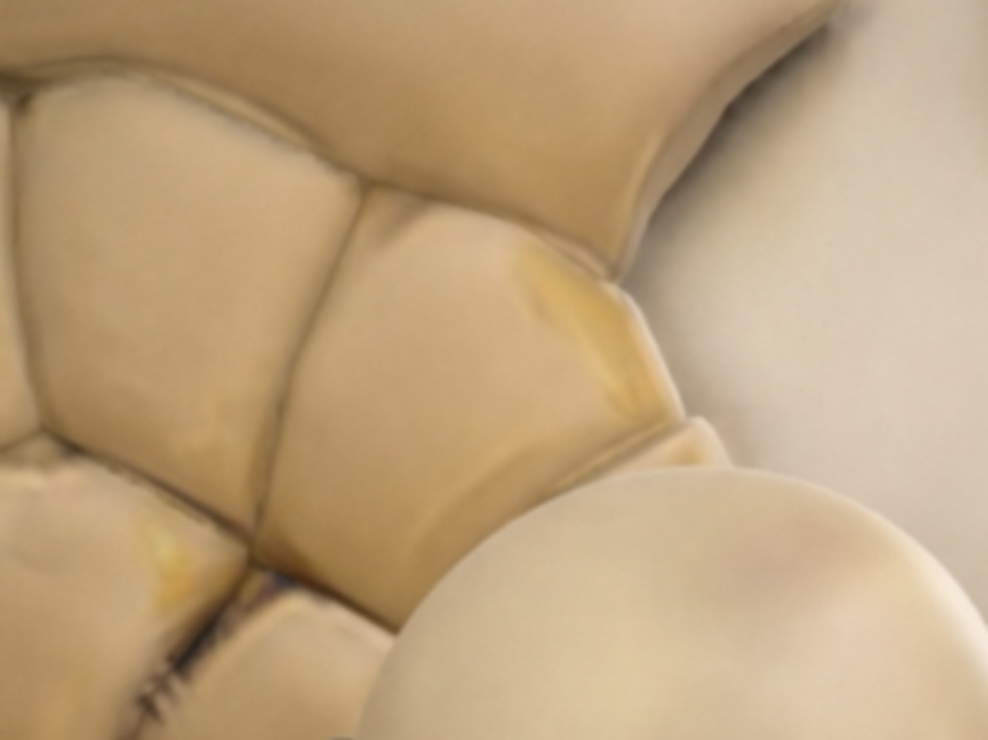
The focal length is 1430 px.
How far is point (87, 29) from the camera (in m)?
0.18
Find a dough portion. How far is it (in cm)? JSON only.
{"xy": [183, 238], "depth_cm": 17.5}
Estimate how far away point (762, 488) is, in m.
0.10
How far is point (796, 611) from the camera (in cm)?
9.4
